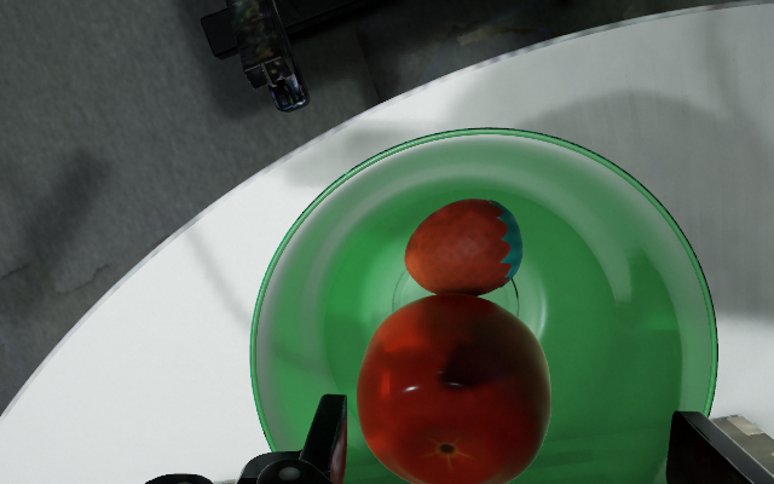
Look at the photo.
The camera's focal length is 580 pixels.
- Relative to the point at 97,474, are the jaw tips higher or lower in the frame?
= Higher.
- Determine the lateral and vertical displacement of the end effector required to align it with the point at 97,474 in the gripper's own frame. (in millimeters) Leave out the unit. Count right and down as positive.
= [-179, 85]
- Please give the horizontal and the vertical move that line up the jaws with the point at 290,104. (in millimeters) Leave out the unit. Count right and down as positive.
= [-85, -96]
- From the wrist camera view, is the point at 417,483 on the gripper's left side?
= Yes.
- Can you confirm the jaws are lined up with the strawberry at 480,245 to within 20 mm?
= No.
